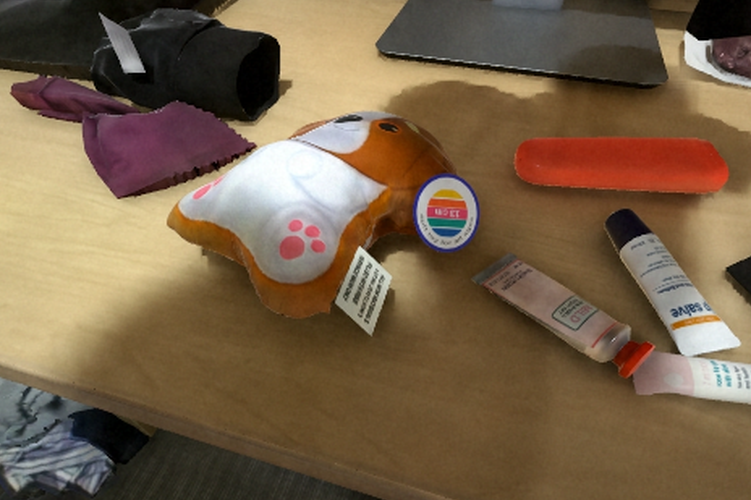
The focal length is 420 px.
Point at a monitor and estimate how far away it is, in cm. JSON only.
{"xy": [468, 34], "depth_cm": 39.2}
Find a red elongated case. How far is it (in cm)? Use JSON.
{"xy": [578, 167], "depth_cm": 24.7}
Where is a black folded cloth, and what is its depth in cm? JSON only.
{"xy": [165, 72], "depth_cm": 28.4}
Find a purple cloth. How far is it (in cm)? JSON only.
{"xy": [110, 131], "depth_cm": 26.6}
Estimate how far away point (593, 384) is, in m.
0.177
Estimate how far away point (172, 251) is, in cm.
22.7
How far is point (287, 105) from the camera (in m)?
0.325
